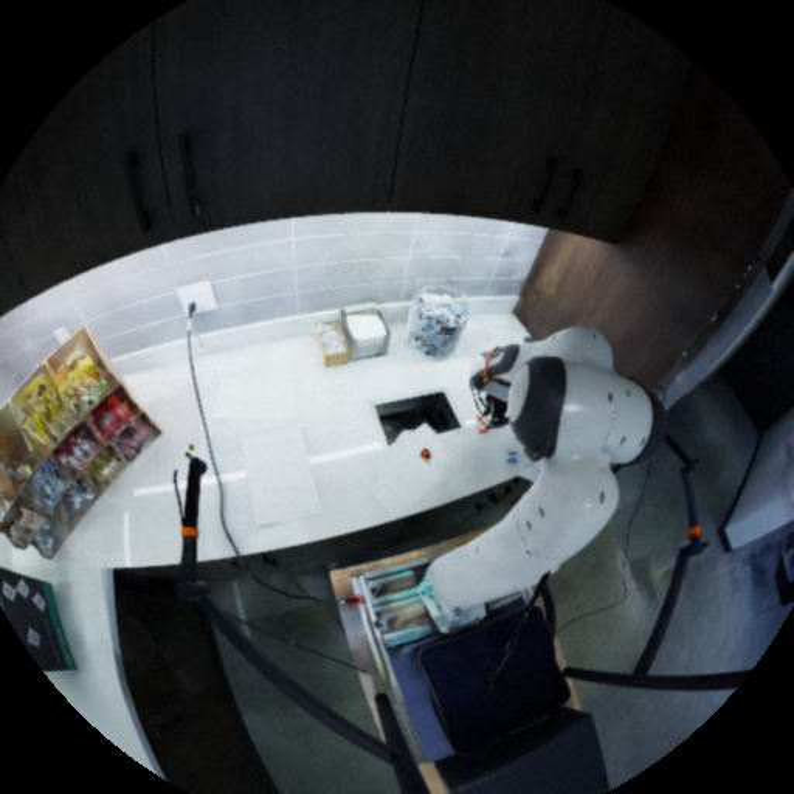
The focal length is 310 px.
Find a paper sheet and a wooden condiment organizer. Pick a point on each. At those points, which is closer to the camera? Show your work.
Paper sheet: at (407, 458), depth ≈ 90.3 cm
Wooden condiment organizer: at (78, 388), depth ≈ 50.8 cm
Comparison: 50.8 < 90.3
Answer: wooden condiment organizer
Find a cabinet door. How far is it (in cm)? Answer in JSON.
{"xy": [596, 193], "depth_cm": 60.0}
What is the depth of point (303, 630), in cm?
117.9
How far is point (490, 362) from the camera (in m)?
0.610
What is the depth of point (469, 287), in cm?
123.5
